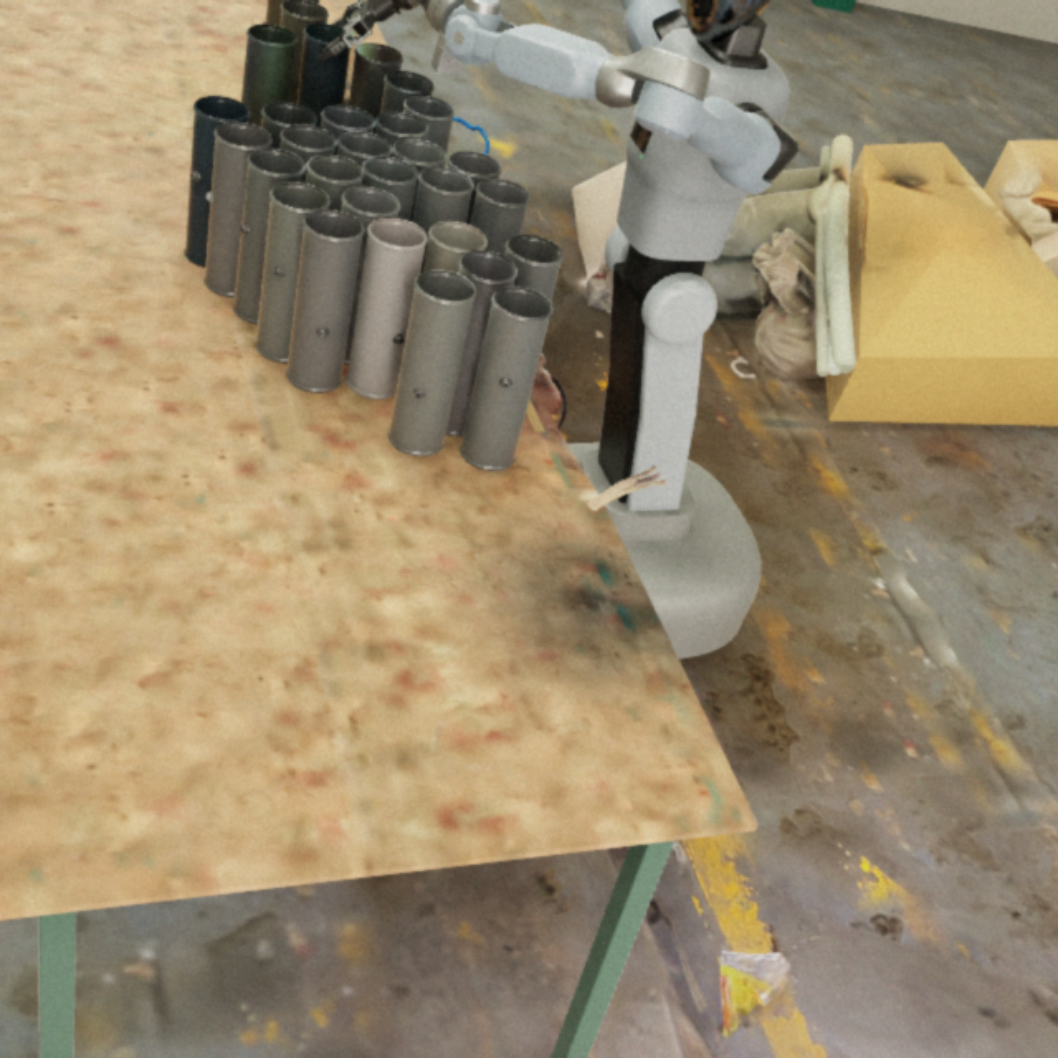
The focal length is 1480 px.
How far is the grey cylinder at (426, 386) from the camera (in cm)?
222.0
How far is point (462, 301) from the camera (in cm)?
207.3
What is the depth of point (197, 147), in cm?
238.3
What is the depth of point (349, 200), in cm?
227.2
